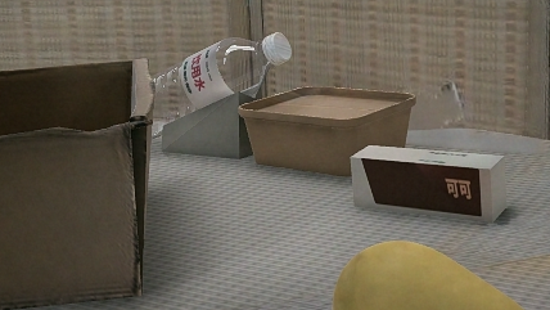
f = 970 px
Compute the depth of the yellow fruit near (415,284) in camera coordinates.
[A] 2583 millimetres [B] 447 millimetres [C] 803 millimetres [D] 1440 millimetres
B
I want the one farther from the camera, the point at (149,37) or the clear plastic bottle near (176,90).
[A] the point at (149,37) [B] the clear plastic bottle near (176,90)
A
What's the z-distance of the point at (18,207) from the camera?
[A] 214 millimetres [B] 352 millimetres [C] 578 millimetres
C
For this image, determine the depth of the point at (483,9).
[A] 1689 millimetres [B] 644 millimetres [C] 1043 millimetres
C
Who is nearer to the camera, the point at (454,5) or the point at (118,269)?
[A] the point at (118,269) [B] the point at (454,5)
A
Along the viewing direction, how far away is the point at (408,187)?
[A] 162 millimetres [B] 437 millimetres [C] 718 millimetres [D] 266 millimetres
C
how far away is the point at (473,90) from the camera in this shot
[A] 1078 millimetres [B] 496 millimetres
A
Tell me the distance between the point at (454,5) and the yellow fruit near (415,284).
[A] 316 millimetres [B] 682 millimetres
B
